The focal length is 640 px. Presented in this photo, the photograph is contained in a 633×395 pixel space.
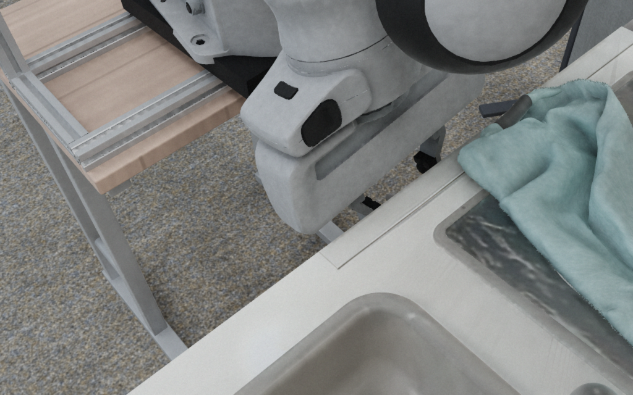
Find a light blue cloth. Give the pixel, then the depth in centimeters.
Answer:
(567,198), 47.0 centimeters

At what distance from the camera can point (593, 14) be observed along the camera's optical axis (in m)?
1.094

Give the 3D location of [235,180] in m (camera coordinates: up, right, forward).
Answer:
(0.032, -0.153, 1.212)

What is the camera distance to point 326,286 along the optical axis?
444 millimetres

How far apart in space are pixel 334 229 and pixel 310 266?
64.6 cm

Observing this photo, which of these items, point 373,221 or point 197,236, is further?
point 197,236

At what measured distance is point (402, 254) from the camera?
1.500 feet

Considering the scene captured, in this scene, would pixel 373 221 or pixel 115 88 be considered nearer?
pixel 373 221

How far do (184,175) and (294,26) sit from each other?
862 millimetres

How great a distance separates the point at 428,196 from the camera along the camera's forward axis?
0.490m

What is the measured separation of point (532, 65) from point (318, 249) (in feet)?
2.147

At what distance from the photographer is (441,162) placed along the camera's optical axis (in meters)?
0.512

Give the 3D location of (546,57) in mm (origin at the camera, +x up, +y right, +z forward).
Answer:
(303, 497, 1393)

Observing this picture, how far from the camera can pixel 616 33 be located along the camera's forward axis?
605 mm

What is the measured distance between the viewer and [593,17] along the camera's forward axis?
109.4 centimetres

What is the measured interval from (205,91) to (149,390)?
0.904 feet

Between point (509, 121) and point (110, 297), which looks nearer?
point (509, 121)

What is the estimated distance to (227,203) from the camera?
1.176 m
